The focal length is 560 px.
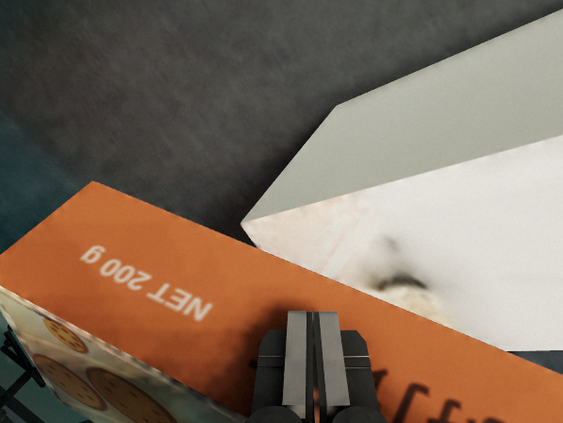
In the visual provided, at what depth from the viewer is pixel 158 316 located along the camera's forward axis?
173 millimetres

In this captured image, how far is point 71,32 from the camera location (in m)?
0.390

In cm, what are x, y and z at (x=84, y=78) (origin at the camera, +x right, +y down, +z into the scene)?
(-14.3, -9.6, 41.4)

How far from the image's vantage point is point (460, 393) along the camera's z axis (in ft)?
0.499

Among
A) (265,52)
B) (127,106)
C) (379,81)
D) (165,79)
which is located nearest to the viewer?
(379,81)

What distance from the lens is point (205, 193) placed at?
428mm

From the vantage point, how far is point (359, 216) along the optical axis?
0.209m

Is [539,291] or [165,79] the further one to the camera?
[165,79]

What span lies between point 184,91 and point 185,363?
9.62 inches

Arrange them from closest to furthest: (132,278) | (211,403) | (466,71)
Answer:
(211,403), (132,278), (466,71)

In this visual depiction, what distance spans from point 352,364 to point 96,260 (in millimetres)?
98

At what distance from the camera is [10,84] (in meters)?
0.467

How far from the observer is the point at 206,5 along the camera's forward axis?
31.7 cm

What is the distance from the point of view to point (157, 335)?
0.168 meters

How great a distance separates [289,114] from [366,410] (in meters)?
0.242

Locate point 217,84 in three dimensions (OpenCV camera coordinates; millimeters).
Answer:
(-40, -79, 351)

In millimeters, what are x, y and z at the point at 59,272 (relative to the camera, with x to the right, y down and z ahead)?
(-73, 20, 186)

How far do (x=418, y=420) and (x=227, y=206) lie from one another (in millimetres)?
293

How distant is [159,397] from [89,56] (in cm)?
29.2

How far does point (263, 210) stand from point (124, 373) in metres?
0.096

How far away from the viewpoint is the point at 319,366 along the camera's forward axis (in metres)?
0.131

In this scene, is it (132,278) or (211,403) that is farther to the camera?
(132,278)
